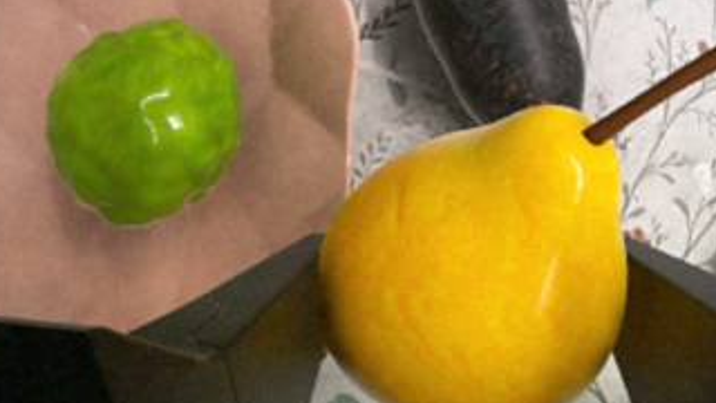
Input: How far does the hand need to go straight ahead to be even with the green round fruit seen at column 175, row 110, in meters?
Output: Approximately 0.071 meters.
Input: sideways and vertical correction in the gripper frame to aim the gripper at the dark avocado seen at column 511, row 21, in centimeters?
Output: Right: 2.3 centimeters; up: 3.8 centimeters.
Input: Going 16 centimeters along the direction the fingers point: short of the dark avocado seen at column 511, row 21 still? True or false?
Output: False.
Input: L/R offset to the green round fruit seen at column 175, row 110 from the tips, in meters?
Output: Left: 0.084 meters.
